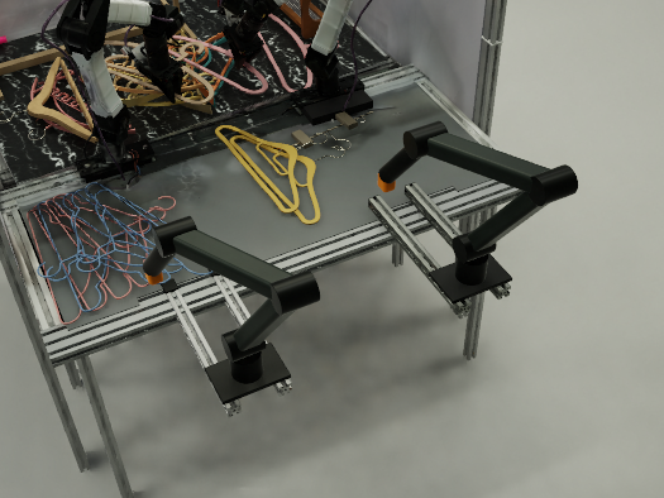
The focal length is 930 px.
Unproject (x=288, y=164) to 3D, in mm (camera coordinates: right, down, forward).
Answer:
(-109, -212, 2342)

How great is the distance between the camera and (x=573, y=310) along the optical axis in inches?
118.54

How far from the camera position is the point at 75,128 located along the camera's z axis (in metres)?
2.43

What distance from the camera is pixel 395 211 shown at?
2232mm

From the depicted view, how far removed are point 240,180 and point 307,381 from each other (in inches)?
30.46

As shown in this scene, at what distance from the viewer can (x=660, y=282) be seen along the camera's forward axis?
3094mm

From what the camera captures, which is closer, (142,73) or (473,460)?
(142,73)

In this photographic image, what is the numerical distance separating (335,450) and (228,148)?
0.91 m

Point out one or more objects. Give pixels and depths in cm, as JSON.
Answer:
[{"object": "mustard hanger", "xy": [292, 156], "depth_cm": 236.5}, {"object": "wooden hanger", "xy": [37, 108], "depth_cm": 249.8}, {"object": "wooden clothes rack", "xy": [36, 57], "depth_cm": 271.9}]

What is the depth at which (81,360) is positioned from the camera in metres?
2.09

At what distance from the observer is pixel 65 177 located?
2357 millimetres

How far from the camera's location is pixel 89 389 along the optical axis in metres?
2.16

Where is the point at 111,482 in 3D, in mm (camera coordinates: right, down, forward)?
(-618, 656, 2566)

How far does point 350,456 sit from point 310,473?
126 millimetres

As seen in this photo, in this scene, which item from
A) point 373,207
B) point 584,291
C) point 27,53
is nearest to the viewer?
point 373,207

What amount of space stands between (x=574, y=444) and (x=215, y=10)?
1707 millimetres

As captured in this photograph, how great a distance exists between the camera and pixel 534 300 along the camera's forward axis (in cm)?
304.6

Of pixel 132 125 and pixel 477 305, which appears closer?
pixel 132 125
